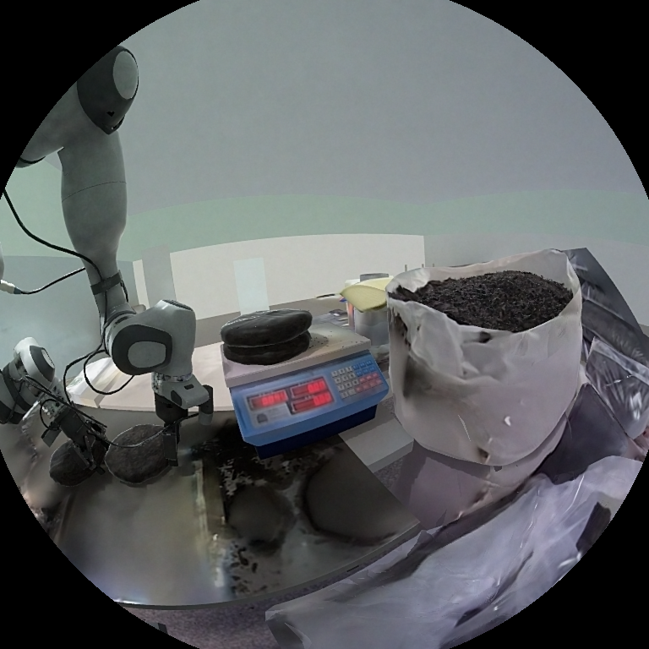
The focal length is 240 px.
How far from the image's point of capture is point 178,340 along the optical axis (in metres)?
0.368

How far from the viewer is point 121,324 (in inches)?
11.31

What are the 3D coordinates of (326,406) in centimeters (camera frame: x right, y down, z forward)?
(0.4, 16.2, 45.7)

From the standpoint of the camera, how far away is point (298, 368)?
1.588 ft

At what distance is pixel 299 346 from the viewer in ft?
1.639

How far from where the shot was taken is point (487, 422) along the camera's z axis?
33.5cm

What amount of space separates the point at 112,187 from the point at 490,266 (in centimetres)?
104.3

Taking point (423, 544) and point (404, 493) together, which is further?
point (404, 493)

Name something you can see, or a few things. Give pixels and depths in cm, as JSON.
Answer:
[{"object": "pale yellow dustpan", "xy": [370, 293], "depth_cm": 86.8}, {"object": "black round cake", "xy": [280, 325], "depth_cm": 46.2}]

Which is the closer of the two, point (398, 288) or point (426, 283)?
point (398, 288)

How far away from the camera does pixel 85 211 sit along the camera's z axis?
0.170m

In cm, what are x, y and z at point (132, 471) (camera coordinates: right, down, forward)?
(-40.4, 31.0, 31.9)

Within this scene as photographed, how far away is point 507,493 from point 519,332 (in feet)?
1.333

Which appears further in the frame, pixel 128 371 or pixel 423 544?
pixel 423 544

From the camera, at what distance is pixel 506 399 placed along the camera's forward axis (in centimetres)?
32.9

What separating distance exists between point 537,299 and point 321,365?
0.605 meters

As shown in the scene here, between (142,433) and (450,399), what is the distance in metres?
0.708

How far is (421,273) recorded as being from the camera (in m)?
0.691
